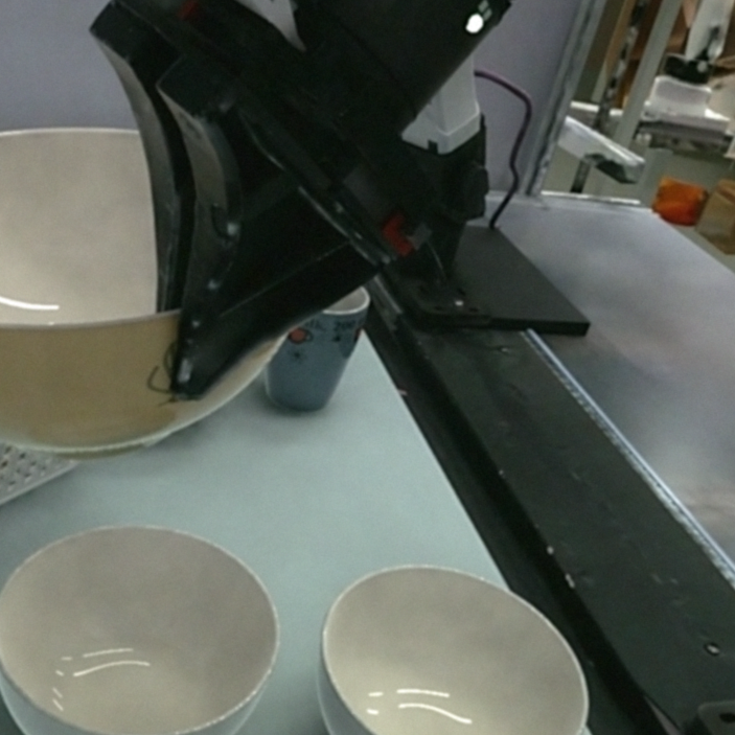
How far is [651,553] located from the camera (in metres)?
0.613

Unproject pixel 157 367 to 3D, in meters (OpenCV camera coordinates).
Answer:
(-0.067, 0.000, 0.292)

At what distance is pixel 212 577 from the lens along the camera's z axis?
0.438 m

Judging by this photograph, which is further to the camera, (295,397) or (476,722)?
(295,397)

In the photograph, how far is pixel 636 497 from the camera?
668 mm

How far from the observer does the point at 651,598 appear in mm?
573

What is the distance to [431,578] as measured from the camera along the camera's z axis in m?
0.458

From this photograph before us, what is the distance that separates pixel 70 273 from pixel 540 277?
2.018 ft

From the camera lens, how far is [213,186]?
24.1 centimetres

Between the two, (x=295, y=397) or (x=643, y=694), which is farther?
(x=295, y=397)

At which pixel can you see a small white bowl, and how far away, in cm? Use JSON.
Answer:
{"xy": [396, 644], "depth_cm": 46.0}

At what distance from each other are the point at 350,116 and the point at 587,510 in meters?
0.466

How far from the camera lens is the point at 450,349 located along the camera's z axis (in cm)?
80.1

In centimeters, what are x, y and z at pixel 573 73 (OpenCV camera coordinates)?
(25.6, -36.6, 116.7)

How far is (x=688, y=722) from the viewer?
19.35 inches

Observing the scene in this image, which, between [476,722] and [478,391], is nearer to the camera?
[476,722]

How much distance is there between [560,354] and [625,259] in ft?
1.046

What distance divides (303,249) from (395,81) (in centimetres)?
6.0
